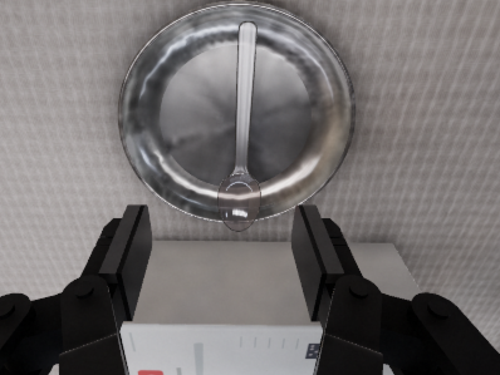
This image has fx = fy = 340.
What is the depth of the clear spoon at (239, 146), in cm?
21.8
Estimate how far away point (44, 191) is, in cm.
25.0
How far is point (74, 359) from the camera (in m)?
0.07
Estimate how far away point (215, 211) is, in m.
0.24
